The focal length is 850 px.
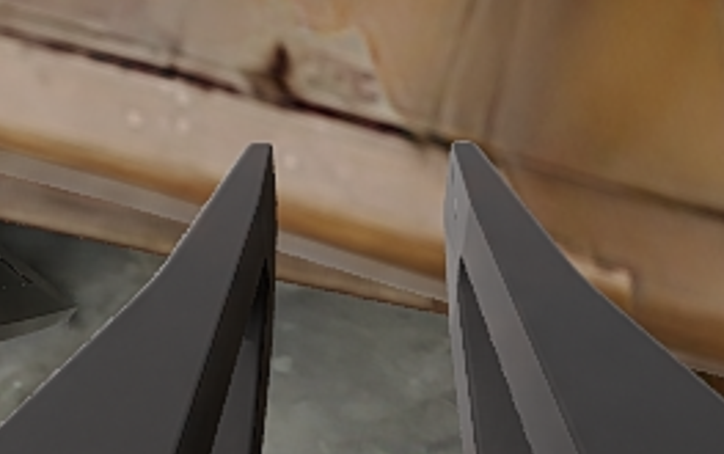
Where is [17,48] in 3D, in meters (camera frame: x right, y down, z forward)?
(-0.068, -0.035, 0.162)

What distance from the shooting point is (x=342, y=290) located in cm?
27.6

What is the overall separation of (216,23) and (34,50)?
36 millimetres

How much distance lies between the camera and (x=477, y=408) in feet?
0.334

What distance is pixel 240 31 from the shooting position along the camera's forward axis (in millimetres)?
166

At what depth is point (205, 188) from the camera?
16.7cm

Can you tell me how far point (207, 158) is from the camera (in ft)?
0.537

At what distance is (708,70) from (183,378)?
139 millimetres

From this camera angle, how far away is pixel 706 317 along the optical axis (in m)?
0.167

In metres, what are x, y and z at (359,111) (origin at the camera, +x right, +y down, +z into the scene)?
(-0.001, -0.023, 0.165)

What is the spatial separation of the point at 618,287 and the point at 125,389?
12.1 centimetres

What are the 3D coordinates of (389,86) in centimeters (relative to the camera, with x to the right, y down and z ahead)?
(0.5, -2.8, 16.7)

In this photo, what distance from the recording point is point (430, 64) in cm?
16.7

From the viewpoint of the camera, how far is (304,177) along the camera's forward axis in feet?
0.538

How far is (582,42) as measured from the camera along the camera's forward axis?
16.8cm
